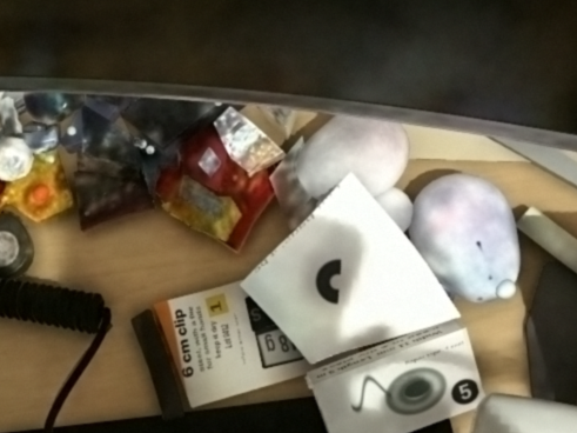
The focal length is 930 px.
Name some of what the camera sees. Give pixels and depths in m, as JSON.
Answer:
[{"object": "pale blue soft toy", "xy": [444, 232], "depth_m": 0.533}]

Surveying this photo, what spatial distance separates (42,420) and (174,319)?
9.8cm

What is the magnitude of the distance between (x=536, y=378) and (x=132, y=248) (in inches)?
9.80

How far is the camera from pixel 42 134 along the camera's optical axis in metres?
0.585

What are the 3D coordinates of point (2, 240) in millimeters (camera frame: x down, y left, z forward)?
(16, 181, 578)

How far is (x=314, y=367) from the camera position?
0.546m

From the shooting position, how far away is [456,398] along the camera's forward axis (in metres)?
0.521

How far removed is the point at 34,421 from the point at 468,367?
25.2 centimetres

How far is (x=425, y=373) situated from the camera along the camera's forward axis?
512mm

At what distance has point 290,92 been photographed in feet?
1.608

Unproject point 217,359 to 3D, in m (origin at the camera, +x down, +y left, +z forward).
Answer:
(0.084, 0.042, 0.550)

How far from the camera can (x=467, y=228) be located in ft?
1.742

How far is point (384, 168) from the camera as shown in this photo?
0.536 metres

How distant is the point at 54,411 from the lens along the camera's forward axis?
20.61 inches

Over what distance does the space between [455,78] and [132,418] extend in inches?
10.52
